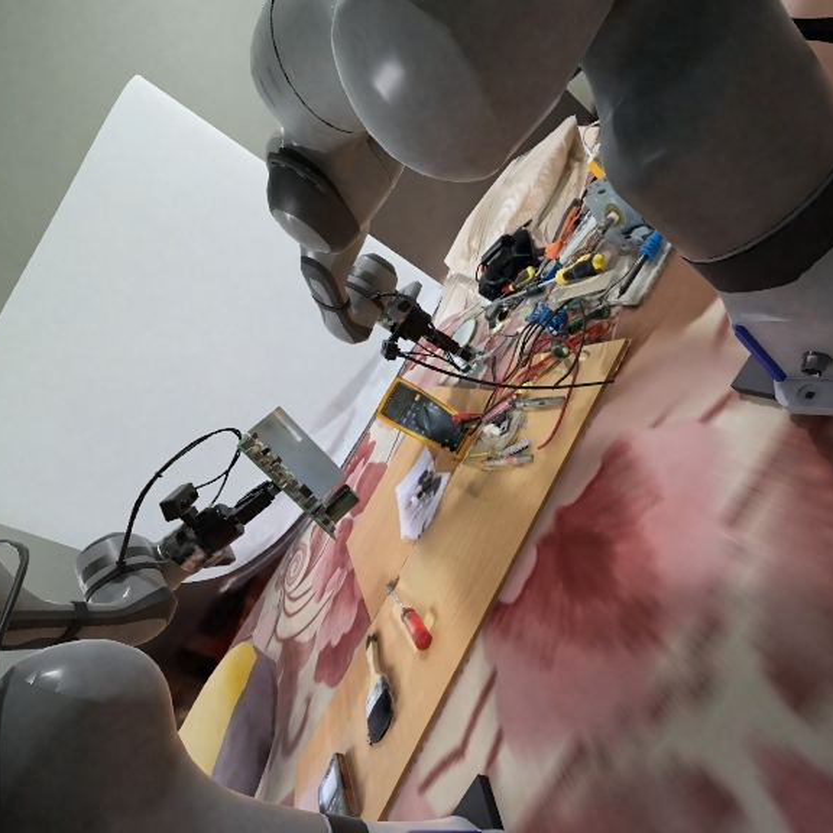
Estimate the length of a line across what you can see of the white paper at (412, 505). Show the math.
True size ≈ 16.8 cm
Opposite edges: (400, 534), (432, 459)
Apparent size = √((432 − 400)² + (534 − 459)²) = 82 px
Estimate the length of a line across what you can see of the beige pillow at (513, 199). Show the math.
True size ≈ 51.9 cm
Opposite edges: (452, 270), (578, 127)
Apparent size = √((578 − 452)² + (270 − 127)²) = 191 px
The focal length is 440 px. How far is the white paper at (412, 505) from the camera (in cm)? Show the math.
Depth = focal length × true size / apparent size = 440 × 16.8 / 82 = 90.1 cm
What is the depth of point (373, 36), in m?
0.173
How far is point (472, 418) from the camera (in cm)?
81.8
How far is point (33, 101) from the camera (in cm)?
148.0
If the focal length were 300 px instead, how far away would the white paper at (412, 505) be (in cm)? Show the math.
Depth = focal length × true size / apparent size = 300 × 16.8 / 82 = 61.5 cm
